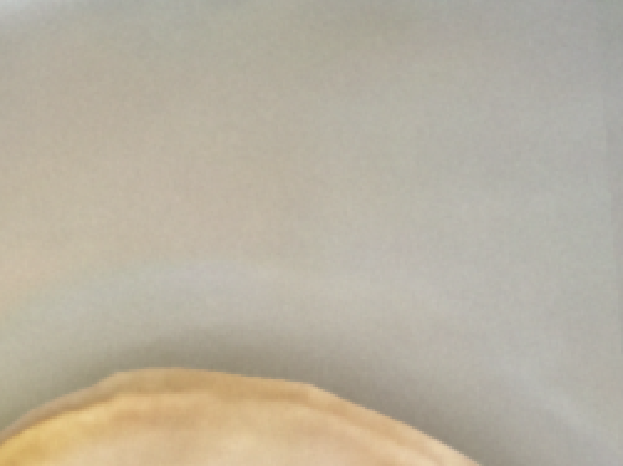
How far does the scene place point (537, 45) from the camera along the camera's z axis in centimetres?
13.4

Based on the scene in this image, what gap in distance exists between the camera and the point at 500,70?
0.439ft

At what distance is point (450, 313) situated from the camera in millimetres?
128

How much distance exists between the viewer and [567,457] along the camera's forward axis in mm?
126

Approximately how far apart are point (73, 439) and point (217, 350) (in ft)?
0.069

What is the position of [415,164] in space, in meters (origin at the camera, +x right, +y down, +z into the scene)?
(0.010, -0.007, 0.131)

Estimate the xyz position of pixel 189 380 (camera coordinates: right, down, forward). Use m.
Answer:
(-0.011, 0.013, 0.113)

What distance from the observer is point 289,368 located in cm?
12.6

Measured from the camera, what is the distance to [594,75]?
134 mm

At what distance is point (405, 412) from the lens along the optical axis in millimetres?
126

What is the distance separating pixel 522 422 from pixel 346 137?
33 mm

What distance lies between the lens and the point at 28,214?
12.8 centimetres

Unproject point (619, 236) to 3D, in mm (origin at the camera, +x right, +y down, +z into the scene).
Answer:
(30, 0, 131)

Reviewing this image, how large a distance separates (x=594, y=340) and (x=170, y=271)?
0.138 feet

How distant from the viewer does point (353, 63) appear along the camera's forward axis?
133mm

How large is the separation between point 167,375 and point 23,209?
1.05 inches
